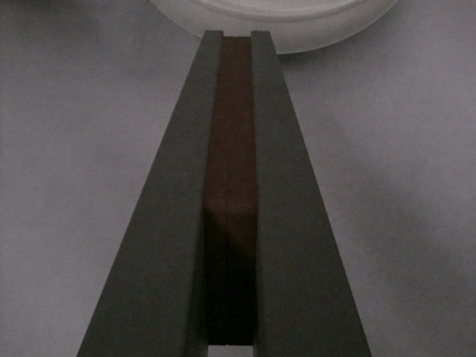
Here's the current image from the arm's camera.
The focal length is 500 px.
Would the gripper still be short of the surface at (x=156, y=79) after advancing 93 mm in the direction it points?
[A] No
[B] Yes
Answer: B
Would the gripper still be short of the surface at (x=313, y=7) after advancing 36 mm in the direction it points?
[A] Yes
[B] No
Answer: A
Would the gripper still be short of the surface at (x=102, y=199) after advancing 40 mm in the direction it points?
[A] Yes
[B] No
Answer: A
Right or left: which way to slide the gripper toward the surface at (x=156, y=79)?
[A] left
[B] right
Answer: A
by how far is the surface at (x=102, y=199) above or below the gripper axis in the wrist cam image
[A] up by 79 mm
[B] down by 79 mm
Answer: B
